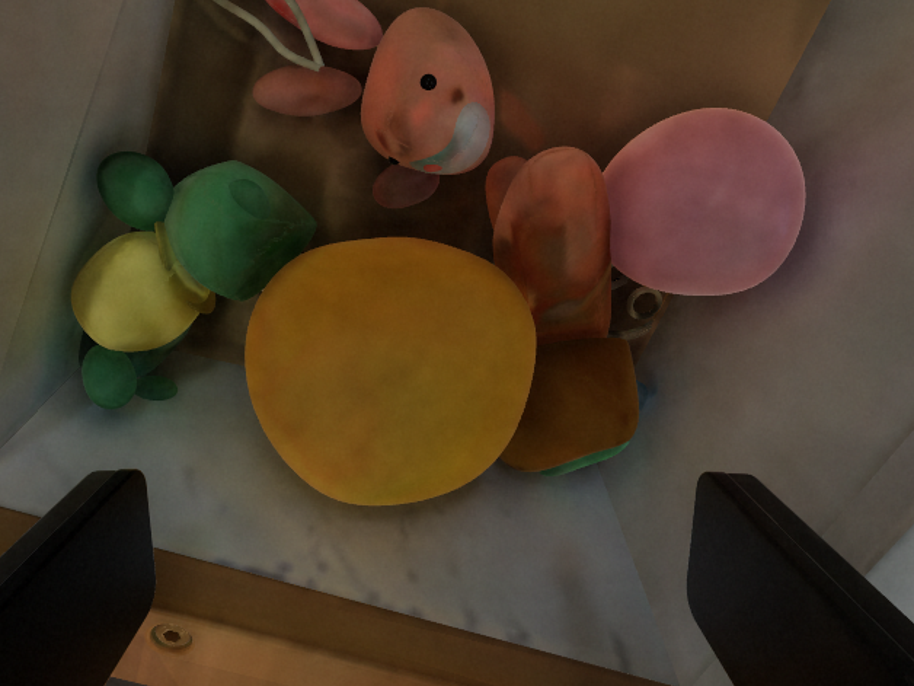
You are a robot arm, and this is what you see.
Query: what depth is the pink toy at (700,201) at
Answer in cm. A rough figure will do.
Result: 12
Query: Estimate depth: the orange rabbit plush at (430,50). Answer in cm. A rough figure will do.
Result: 12
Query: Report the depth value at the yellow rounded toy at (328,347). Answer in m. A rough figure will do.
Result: 0.11
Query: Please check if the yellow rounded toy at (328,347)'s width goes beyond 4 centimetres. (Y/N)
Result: Y
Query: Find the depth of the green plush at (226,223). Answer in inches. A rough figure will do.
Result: 5
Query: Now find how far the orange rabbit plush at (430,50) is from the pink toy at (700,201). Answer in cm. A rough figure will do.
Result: 6
